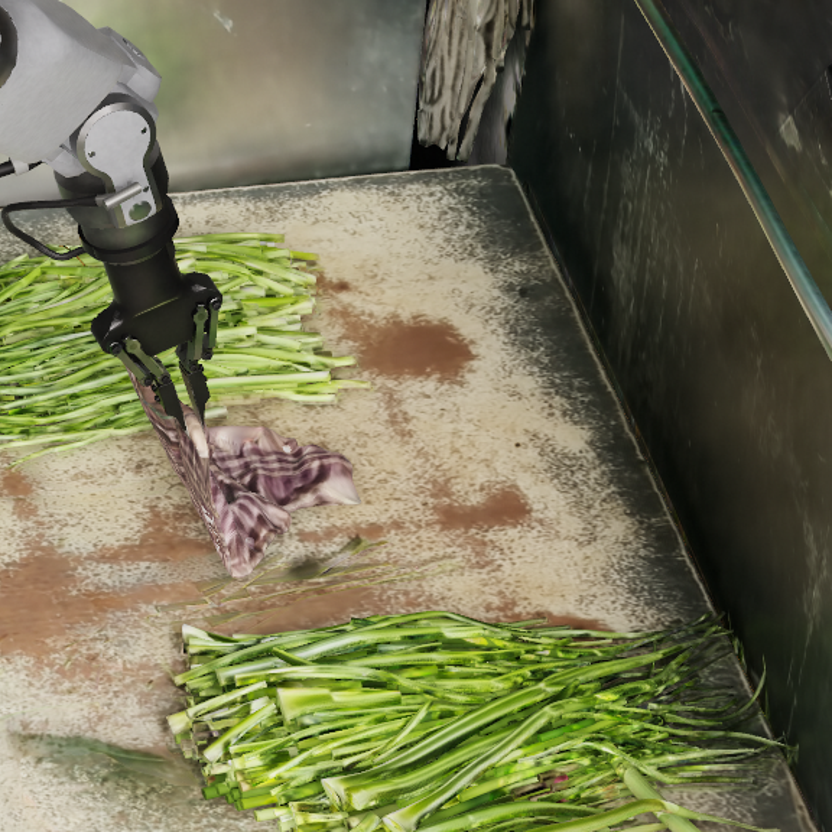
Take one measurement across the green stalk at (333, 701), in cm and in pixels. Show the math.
Physical span ~ 8.6 cm
Endpoints: (280, 705), (401, 697)
Apparent span = sqrt((401 - 280)**2 + (705 - 697)**2) = 121 px
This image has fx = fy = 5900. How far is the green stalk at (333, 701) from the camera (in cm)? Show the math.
Distance = focal length * physical span / apparent span = 5900 * 8.6 / 121 = 419.3 cm
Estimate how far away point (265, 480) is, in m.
4.342
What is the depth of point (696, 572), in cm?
431.4
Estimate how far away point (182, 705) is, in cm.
417.6
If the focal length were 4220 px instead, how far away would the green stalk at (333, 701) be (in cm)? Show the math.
Distance = focal length * physical span / apparent span = 4220 * 8.6 / 121 = 299.9 cm
